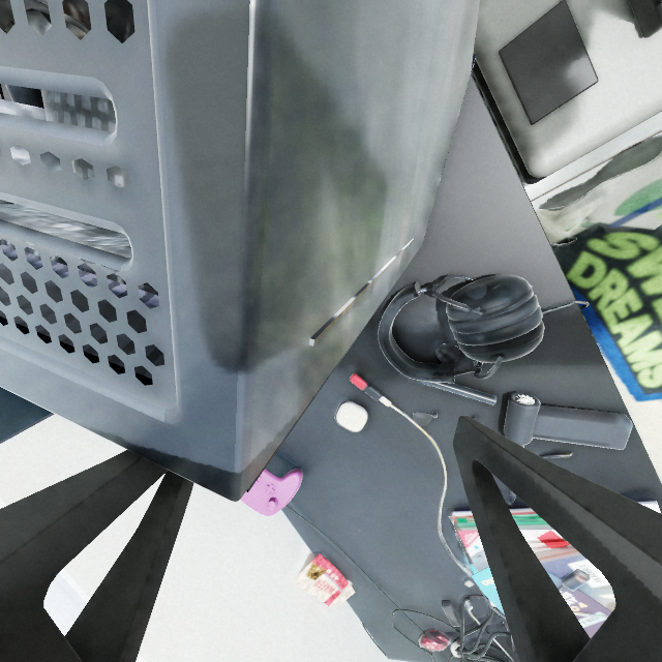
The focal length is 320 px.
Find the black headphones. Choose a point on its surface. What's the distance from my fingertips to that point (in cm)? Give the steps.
Where the fingertips would meet: pixel (330, 427), depth ≈ 11.4 cm
Black headphones: pixel (488, 314), depth ≈ 37.3 cm
Forward = object depth - fingertip depth = 37.3 - 11.4 = 25.9 cm
Right of the fingertips ≈ 18.7 cm
Down from the fingertips ≈ -5.4 cm
Distance = sqrt(forward^2 + right^2 + down^2) = sqrt(25.9^2 + 18.7^2 + (-5.4)^2) = 32.4 cm
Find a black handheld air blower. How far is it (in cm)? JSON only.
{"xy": [607, 427], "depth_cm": 43.3}
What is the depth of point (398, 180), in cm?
13.6
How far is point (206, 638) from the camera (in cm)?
57.8
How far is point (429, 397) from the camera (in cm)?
54.2
